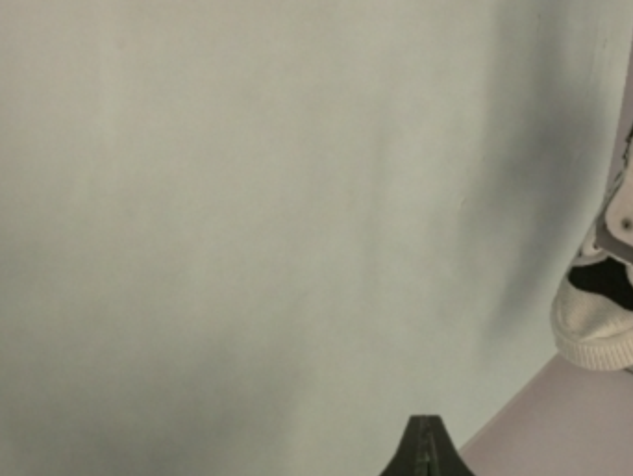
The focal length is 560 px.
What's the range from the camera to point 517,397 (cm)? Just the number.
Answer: 62.7
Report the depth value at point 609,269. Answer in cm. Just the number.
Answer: 37.3
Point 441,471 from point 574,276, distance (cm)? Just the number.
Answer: 30.6
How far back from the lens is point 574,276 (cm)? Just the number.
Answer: 39.1
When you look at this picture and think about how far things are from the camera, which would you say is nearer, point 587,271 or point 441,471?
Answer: point 441,471
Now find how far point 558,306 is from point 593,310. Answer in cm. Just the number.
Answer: 2.8
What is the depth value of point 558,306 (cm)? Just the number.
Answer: 39.2
